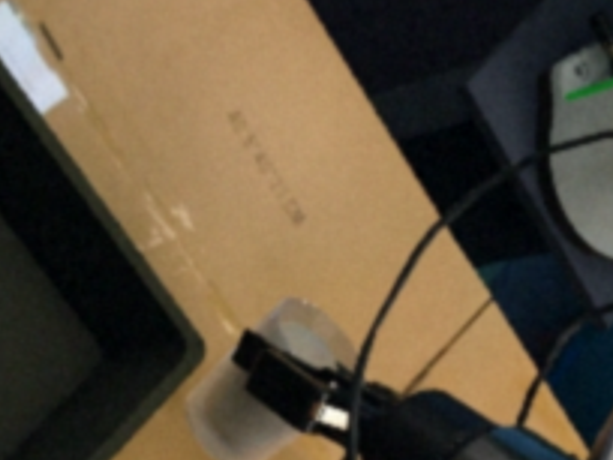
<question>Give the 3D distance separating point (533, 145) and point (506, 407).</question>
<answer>0.20 m</answer>
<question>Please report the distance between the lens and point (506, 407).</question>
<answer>1.27 m</answer>
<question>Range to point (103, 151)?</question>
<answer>1.08 m</answer>
